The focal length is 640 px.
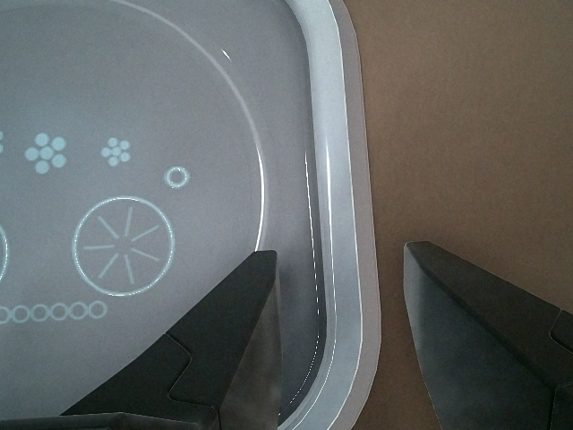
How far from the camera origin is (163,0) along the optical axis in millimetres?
132

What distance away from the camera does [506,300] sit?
80 mm

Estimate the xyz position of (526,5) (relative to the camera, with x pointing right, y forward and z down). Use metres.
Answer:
(0.050, 0.133, -0.044)

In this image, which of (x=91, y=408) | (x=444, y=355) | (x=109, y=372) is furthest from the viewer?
(x=109, y=372)

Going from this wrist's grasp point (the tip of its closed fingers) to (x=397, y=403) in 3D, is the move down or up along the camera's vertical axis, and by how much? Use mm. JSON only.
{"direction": "down", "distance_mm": 26}

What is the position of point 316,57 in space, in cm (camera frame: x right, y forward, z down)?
(0.6, 12.4, -3.0)

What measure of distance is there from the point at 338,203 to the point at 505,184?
0.035m

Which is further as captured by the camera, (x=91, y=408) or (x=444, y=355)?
(x=444, y=355)

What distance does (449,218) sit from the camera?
0.416 ft

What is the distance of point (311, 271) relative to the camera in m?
0.124

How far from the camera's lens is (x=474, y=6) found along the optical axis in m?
0.133

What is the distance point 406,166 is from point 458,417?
0.057 m

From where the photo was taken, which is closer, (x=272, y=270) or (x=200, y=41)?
(x=272, y=270)

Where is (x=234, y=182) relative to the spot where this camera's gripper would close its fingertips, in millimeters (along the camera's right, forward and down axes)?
(-20, 15, -17)

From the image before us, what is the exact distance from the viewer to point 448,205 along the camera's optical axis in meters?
0.127

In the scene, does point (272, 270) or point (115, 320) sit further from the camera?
point (115, 320)

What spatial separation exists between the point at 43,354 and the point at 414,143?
8.4cm

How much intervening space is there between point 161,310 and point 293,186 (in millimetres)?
35

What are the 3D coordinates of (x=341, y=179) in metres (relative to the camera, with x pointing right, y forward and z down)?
(0.010, 0.120, -0.007)

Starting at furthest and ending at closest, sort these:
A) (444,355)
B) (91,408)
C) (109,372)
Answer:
(109,372) > (444,355) > (91,408)

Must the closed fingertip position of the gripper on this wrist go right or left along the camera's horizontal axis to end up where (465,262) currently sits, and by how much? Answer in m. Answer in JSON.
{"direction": "right", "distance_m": 0.017}

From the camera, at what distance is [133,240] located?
0.126 metres

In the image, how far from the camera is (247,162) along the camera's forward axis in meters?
0.127

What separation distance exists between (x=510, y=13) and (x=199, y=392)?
0.107 metres

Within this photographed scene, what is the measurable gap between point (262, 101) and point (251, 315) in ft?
0.198

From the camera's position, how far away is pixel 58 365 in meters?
0.123

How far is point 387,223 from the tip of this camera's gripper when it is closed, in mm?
20
